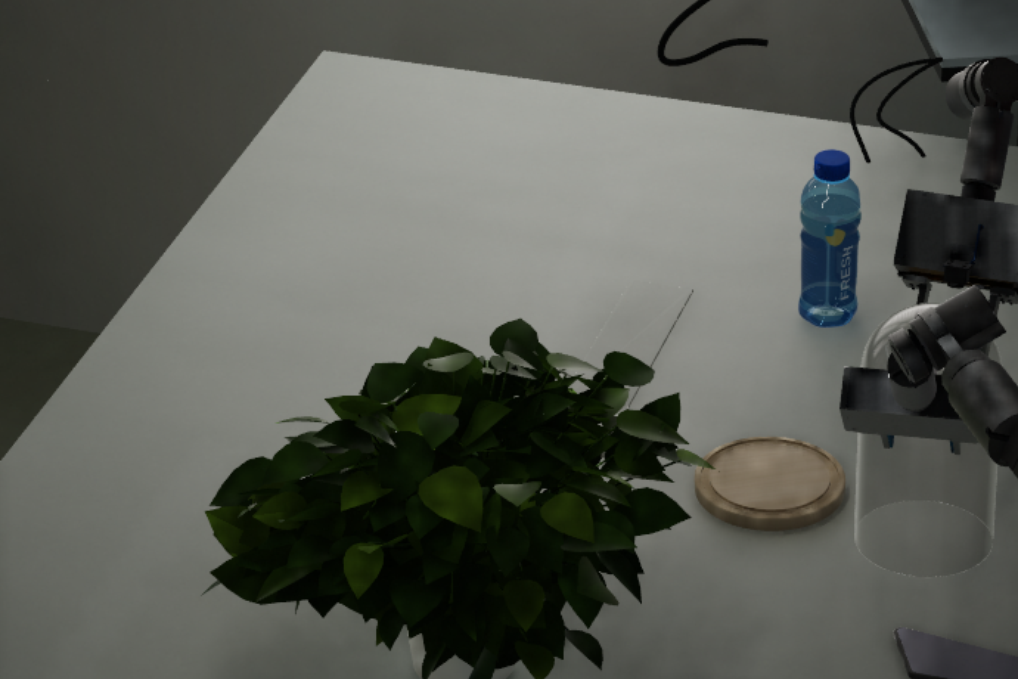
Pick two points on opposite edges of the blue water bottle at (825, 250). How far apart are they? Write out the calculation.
True span ≈ 6.6 cm
Edge pixels: (801, 250), (858, 251)
Span in the image = √((858 − 801)² + (251 − 250)²) = 57 px
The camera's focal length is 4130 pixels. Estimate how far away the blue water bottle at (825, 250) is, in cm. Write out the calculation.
Depth = focal length × true span / span in the image = 4130 × 6.6 / 57 = 478.2 cm
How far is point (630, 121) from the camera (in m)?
5.223
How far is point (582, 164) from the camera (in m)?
5.126
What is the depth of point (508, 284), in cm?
487.2
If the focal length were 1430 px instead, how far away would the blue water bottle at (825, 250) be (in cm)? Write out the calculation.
Depth = focal length × true span / span in the image = 1430 × 6.6 / 57 = 165.6 cm
